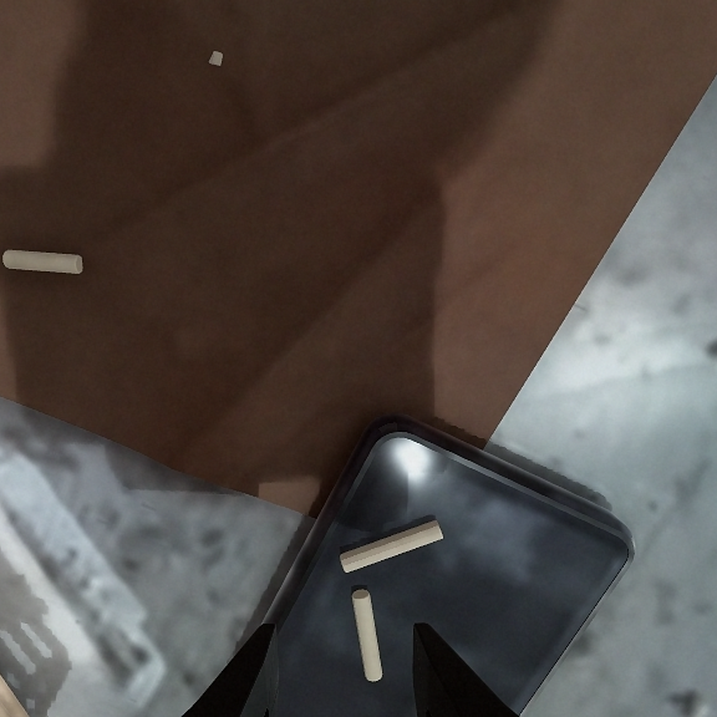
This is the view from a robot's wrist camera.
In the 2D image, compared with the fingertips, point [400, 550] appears higher.
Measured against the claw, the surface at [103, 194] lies left.
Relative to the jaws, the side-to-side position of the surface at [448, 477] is 2.7cm to the right.
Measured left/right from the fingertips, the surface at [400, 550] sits 1.5cm to the right.
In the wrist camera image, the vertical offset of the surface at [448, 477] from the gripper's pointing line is 2.3cm up.
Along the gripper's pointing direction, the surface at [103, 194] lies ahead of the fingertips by 4.1cm.
